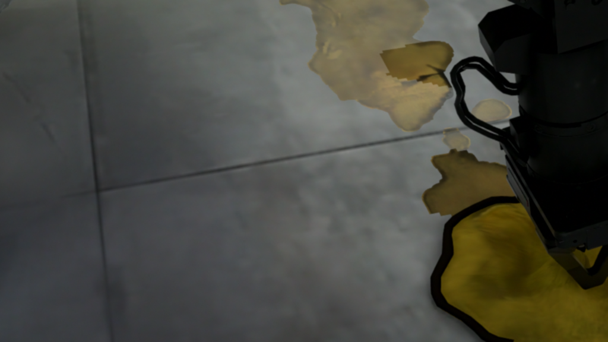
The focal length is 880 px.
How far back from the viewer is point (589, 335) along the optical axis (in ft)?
1.857

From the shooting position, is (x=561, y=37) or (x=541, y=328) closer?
(x=561, y=37)

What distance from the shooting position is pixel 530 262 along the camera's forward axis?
2.025ft

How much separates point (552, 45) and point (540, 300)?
21.2 cm

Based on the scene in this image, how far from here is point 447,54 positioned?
32.65 inches

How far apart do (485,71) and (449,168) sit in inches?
9.24

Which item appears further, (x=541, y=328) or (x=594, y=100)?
(x=541, y=328)

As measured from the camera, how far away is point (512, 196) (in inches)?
26.15

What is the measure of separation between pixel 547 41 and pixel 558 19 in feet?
0.121

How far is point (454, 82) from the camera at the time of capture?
477mm

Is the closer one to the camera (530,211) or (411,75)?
(530,211)

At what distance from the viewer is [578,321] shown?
1.866 ft

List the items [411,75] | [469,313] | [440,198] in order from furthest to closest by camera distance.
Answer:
1. [411,75]
2. [440,198]
3. [469,313]

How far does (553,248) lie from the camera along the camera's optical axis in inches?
20.64

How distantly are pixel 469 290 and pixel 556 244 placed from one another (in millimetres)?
104

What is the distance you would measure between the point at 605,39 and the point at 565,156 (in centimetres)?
7.6

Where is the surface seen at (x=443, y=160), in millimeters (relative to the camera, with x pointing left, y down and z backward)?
(-114, -9, -718)

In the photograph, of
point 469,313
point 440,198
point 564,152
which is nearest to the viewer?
point 564,152

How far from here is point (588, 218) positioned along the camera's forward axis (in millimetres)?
499

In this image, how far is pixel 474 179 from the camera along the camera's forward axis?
0.701 m

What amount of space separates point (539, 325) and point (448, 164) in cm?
18.3

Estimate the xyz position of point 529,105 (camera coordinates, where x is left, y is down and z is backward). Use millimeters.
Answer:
(-125, -36, -485)

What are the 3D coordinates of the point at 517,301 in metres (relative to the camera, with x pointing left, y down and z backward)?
(-0.142, 0.087, -0.585)
